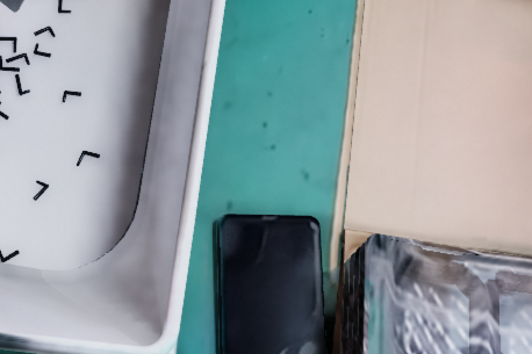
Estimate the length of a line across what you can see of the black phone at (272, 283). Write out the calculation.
Physical size ≈ 7.7 cm
Edges: (217, 285), (322, 282)
Size in pixels = sqrt((322 - 217)^2 + (285 - 282)^2) = 105 px
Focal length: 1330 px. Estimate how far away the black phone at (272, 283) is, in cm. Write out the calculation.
Depth = focal length * physical size / size in pixels = 1330 * 7.7 / 105 = 97.5 cm
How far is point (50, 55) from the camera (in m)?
1.029
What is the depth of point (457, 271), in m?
0.921
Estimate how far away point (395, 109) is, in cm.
103.1
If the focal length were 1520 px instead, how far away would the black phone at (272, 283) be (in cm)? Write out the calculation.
Depth = focal length * physical size / size in pixels = 1520 * 7.7 / 105 = 111.5 cm
